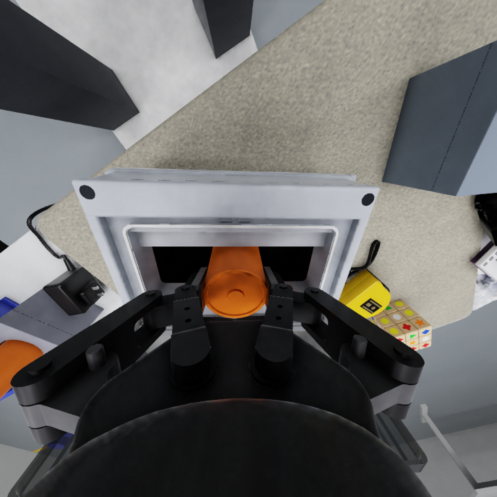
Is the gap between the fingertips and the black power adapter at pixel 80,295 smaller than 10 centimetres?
No.
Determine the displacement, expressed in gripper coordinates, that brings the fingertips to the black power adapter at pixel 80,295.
Left 23.8 centimetres, down 7.2 centimetres, forward 11.5 centimetres.
